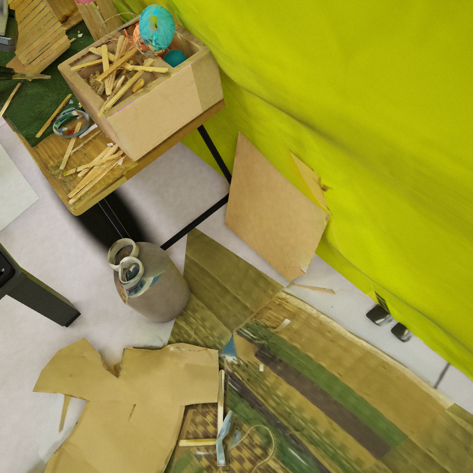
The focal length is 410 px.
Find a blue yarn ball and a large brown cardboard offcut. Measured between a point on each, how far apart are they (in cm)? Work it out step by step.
Blue yarn ball: at (159, 21), depth ≈ 60.7 cm
Large brown cardboard offcut: at (141, 403), depth ≈ 72.4 cm
Gap in the image plane ≈ 61.2 cm
Depth gap = 72.4 - 60.7 = 11.7 cm
Distance = √(gap in the image plane² + depth gap²) = √(61.2² + 11.7²) = 62.3 cm
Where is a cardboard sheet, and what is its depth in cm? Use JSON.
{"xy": [283, 238], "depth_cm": 77.5}
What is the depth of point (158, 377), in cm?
74.1
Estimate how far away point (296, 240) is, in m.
0.751
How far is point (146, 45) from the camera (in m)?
0.638
